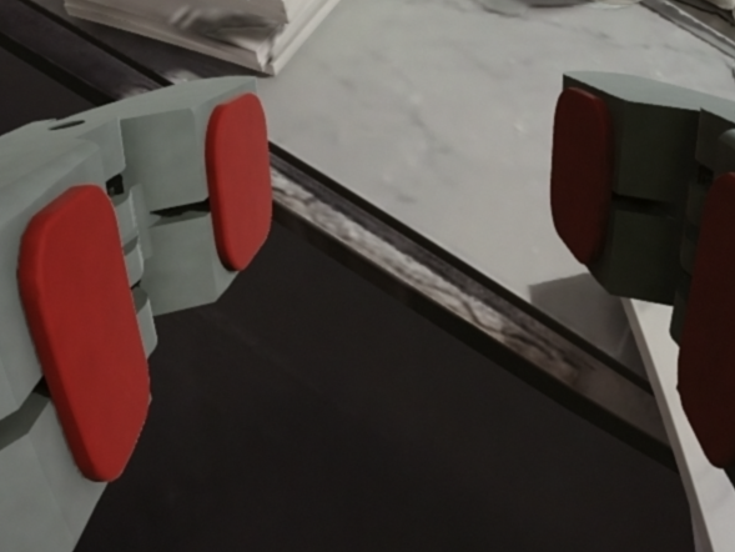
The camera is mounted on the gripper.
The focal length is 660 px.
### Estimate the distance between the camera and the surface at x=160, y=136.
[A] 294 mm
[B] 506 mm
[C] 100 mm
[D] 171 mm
C

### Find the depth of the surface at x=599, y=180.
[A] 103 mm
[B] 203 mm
A

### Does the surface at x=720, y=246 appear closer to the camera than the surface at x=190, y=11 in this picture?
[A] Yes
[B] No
A

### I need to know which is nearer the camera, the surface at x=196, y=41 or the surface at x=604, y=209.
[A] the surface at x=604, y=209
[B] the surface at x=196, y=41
A

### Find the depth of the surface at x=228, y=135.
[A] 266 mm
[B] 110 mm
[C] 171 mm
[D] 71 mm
B

